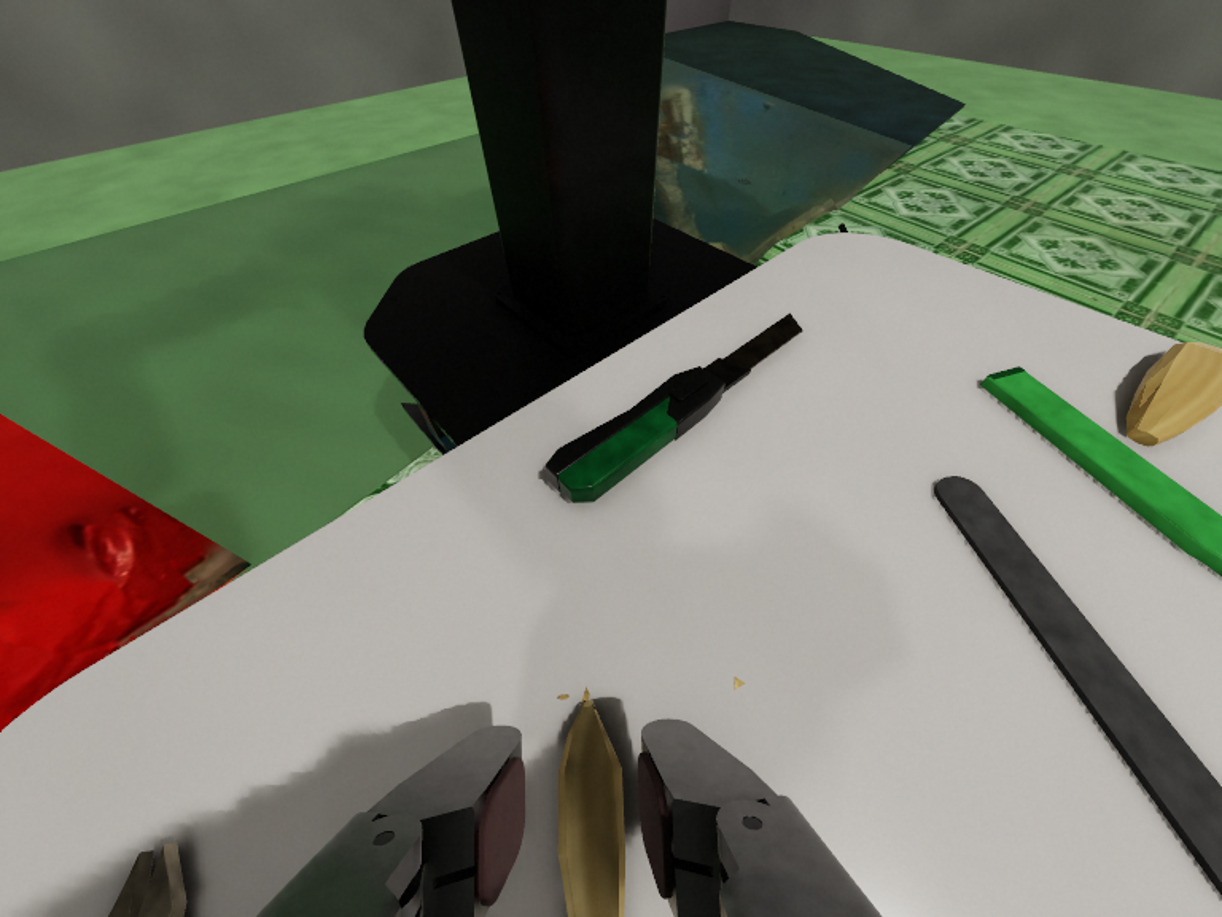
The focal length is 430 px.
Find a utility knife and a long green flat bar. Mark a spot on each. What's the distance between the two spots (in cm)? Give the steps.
Utility knife: pixel (578, 470), depth ≈ 28.1 cm
Long green flat bar: pixel (1144, 497), depth ≈ 27.5 cm
Offset in the image plane ≈ 36.3 cm
Depth offset = 28.1 - 27.5 = 0.6 cm
Total distance = √(offset in the image plane² + depth offset²) = √(36.3² + 0.6²) = 36.3 cm
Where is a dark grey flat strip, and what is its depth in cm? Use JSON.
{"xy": [1155, 749], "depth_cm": 20.0}
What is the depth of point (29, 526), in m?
0.329
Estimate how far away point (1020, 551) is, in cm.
26.1
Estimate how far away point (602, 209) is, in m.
0.448
